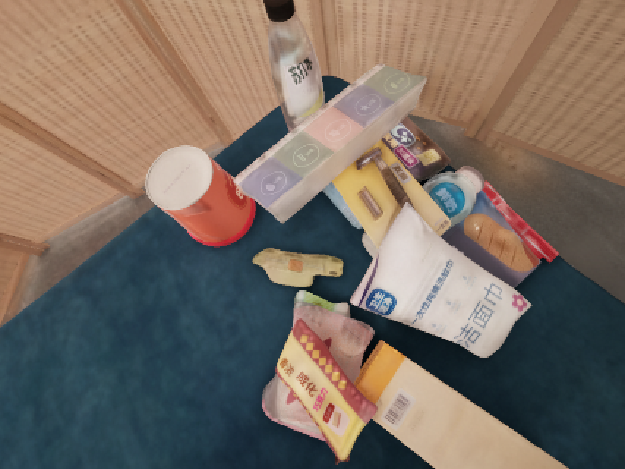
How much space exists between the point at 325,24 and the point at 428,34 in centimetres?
35.6

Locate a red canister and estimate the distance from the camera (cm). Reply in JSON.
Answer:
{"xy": [208, 198], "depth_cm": 36.6}

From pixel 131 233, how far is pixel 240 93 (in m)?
0.883

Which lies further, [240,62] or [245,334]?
[240,62]

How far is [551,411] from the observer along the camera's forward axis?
34.5 centimetres

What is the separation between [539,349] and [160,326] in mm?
506

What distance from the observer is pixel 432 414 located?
0.300 metres

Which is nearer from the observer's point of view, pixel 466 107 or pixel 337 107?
pixel 337 107

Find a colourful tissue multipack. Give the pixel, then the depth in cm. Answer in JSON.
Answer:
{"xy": [287, 194], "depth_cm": 35.2}

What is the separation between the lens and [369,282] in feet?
1.117

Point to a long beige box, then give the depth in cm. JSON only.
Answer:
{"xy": [466, 430], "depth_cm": 29.2}

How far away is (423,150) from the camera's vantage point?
404mm

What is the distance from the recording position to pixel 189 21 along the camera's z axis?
2.922ft

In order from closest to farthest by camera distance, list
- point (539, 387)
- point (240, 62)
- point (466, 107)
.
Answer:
point (539, 387) → point (240, 62) → point (466, 107)

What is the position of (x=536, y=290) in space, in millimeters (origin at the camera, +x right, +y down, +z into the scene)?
(291, 73, 384)

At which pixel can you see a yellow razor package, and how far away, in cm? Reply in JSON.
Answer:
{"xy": [371, 173], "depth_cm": 39.5}

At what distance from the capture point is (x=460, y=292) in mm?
330

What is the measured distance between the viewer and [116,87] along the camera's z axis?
3.166 feet

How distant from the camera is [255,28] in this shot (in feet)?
3.236

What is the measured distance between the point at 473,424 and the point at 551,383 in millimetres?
141

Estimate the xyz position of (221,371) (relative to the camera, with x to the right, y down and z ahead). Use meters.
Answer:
(-0.122, 0.185, 0.412)
